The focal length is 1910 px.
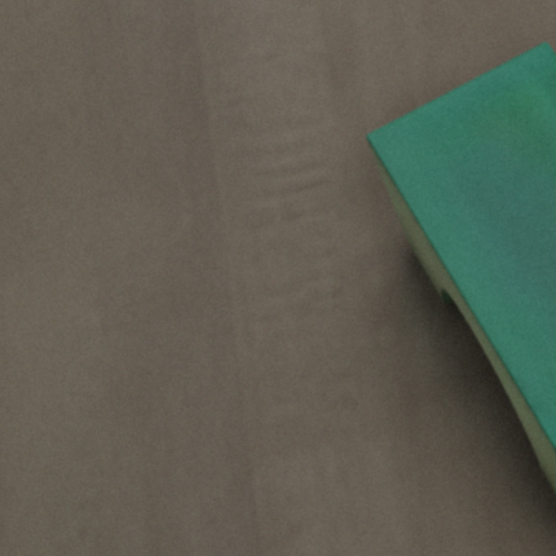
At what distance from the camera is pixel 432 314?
1.189ft

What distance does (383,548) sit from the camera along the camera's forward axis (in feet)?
1.12

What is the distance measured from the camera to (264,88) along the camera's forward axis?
40.2 cm

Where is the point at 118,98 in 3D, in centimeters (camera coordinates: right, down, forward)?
(-3.4, -3.8, 41.1)

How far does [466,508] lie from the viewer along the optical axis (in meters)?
0.34

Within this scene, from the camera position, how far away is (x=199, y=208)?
1.281 ft

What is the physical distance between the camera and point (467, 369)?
0.35 metres

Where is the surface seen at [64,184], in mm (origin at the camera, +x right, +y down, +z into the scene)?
(-44, -20, 403)

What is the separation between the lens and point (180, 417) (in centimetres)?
36.6

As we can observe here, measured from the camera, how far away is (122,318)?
381 mm

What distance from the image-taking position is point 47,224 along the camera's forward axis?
1.308 feet
